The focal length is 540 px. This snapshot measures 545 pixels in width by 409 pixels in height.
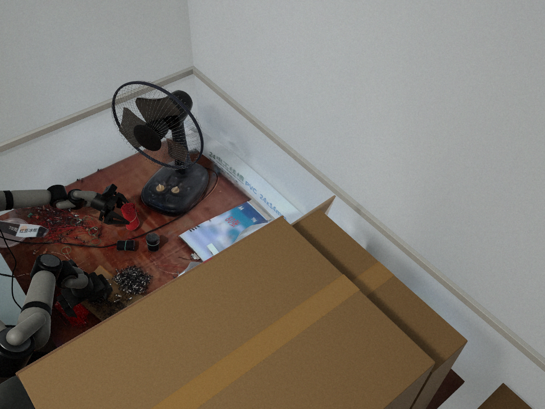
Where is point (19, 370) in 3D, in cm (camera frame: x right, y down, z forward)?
(-48.9, 32.2, 104.7)

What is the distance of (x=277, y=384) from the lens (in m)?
1.044

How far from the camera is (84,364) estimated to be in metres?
1.059

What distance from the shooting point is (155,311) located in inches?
44.98

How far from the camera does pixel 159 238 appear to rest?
6.120 feet

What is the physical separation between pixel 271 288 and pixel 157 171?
3.497 feet

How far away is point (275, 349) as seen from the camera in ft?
3.582

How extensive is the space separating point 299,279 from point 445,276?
505 millimetres

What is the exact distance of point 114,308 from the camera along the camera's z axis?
1737 mm

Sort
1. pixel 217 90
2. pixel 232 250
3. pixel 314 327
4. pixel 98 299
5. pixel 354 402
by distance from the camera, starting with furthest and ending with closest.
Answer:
pixel 217 90 → pixel 98 299 → pixel 232 250 → pixel 314 327 → pixel 354 402

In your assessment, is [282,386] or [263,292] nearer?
[282,386]

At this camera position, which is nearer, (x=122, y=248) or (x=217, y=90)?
(x=122, y=248)

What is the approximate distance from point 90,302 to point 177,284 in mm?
686

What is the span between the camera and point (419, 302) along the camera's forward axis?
4.129 ft

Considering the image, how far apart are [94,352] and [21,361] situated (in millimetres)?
144

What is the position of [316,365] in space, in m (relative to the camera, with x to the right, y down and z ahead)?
(0.087, 0.319, 1.072)

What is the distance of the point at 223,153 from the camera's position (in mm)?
2132
